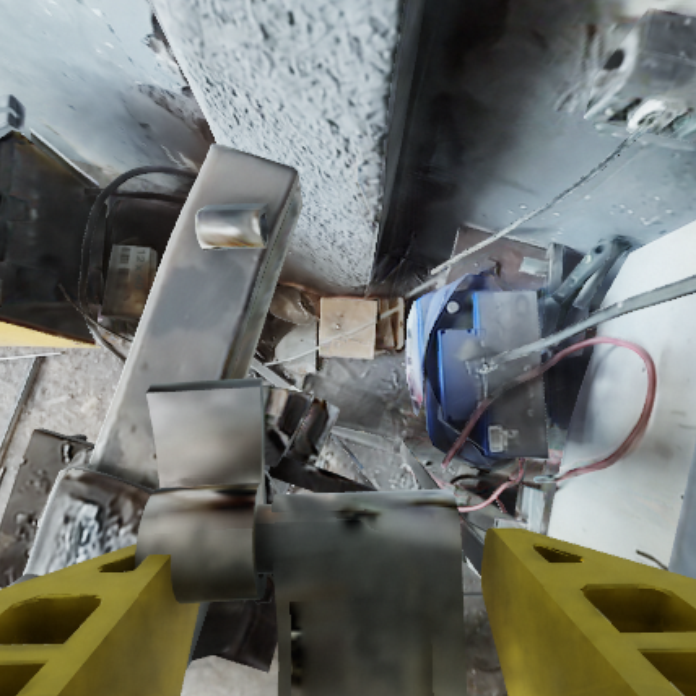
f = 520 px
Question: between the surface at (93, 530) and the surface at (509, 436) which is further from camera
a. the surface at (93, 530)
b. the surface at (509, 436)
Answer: b

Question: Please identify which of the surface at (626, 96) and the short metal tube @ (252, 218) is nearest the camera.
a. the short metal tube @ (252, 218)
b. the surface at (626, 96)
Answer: a

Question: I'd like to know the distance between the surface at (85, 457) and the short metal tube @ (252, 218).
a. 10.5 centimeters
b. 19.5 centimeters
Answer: b

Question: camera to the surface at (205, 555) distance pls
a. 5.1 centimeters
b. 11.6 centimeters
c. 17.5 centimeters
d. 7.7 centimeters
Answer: d

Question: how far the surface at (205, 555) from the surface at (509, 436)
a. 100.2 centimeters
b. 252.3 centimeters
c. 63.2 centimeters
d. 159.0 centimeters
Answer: c

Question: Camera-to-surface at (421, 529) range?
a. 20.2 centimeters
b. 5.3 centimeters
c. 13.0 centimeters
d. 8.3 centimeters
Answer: d

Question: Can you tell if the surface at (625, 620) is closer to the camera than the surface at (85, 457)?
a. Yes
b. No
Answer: a

